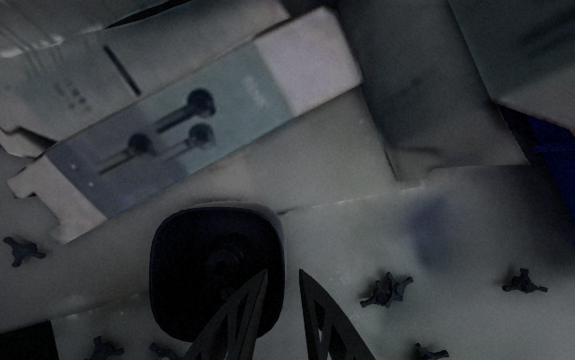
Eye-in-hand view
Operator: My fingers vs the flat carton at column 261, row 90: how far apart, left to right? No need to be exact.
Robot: 2 centimetres to the left.
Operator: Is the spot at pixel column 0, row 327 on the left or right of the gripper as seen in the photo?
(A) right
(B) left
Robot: B
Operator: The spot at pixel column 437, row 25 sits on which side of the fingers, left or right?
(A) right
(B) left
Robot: A
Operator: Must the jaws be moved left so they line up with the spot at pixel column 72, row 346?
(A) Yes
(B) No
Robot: A
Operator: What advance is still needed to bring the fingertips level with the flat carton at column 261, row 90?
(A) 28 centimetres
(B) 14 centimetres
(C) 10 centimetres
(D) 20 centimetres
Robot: C
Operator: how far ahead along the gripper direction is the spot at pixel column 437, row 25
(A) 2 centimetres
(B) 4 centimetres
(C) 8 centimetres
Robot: C
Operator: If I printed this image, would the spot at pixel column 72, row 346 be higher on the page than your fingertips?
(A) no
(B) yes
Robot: A
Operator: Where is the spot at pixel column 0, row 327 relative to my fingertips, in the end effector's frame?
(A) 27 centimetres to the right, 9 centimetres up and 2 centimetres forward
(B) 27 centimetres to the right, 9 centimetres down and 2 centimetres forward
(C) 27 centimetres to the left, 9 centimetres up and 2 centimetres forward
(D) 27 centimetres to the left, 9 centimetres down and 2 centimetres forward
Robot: D
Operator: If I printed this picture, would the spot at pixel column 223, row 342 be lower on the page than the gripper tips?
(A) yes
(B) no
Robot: A
